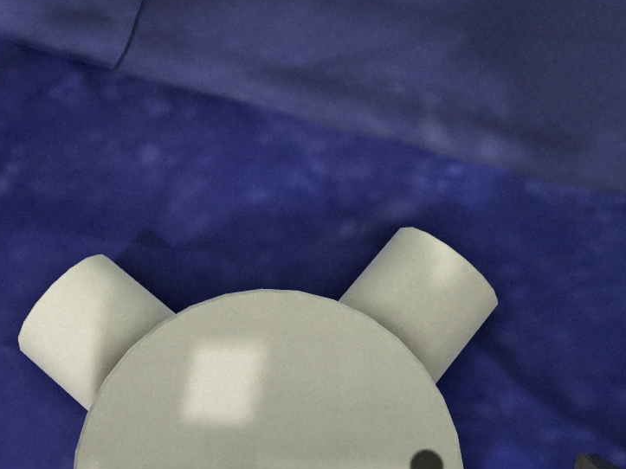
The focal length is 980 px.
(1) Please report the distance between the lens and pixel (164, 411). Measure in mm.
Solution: 166 millimeters from the camera.
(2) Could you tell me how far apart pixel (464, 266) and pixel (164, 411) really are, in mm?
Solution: Around 61 millimeters, point to point.
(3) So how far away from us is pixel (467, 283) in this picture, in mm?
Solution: Pixel (467, 283) sits about 183 millimeters away.
